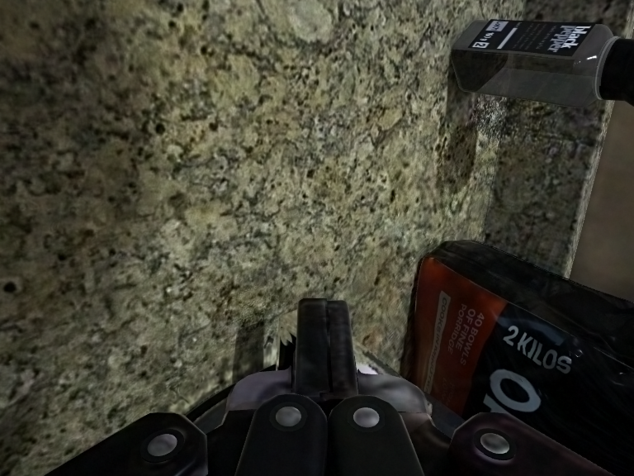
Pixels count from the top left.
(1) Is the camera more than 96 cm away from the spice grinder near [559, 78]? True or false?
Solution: False
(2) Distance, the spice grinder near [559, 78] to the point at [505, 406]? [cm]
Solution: About 31.0 cm
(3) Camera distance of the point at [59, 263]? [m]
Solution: About 0.286 m
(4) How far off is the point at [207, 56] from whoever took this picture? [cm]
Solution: About 30.7 cm
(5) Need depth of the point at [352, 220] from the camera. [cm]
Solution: About 45.2 cm
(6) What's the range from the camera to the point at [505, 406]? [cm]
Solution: About 49.8 cm
